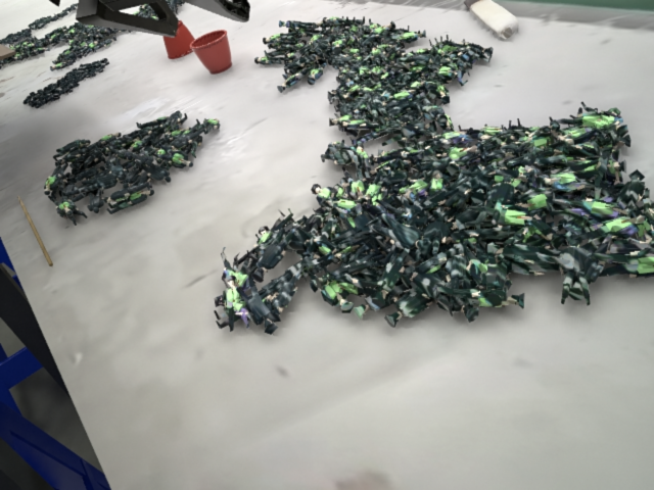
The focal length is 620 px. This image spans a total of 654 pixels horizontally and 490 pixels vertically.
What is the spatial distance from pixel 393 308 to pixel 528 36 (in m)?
0.282

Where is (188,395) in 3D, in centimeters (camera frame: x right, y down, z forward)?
(-6.2, 6.8, 28.0)

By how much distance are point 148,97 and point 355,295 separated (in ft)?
1.371

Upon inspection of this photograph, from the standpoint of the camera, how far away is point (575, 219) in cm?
27.7

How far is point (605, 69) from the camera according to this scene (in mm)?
388

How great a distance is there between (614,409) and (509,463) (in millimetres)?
40

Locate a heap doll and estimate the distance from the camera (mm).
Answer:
(272,251), 318 mm

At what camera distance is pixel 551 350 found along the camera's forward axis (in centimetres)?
23.8

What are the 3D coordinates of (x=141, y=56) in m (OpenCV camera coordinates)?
(-0.225, -0.228, 0.756)

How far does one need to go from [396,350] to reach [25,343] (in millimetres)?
911

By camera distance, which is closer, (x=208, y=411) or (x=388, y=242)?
(x=208, y=411)

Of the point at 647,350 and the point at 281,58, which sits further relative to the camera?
the point at 281,58

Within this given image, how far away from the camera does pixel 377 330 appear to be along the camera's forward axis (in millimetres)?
275

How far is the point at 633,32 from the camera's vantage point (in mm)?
416

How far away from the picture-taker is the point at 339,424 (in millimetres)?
242

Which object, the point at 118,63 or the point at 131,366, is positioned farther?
the point at 118,63

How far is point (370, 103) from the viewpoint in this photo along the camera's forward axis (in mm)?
417

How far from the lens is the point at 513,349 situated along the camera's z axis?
24.4 centimetres
